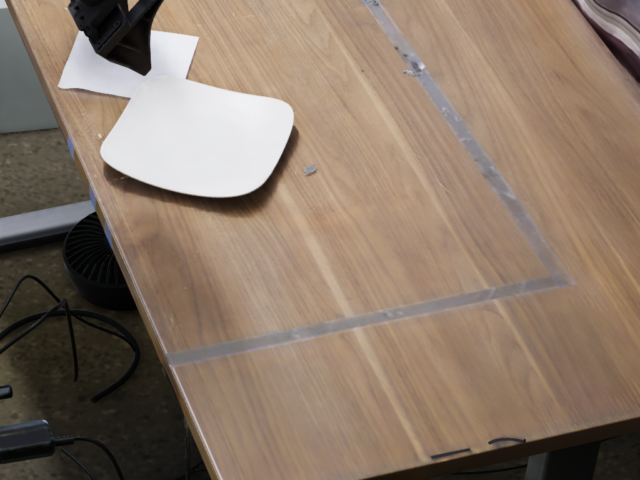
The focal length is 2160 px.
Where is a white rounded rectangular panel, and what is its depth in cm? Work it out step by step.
Position in the image: (247, 147)
Endpoints: (117, 121), (280, 157)
Size in the image = √((280 − 117)² + (157 − 121)²) = 167 px
True size ≈ 21.0 cm
Distance from the camera = focal length × true size ÷ size in the image = 2160 × 21.0 ÷ 167 = 271.6 cm
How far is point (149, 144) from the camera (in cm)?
264.7
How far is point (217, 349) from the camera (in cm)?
238.8
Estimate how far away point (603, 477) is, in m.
3.480
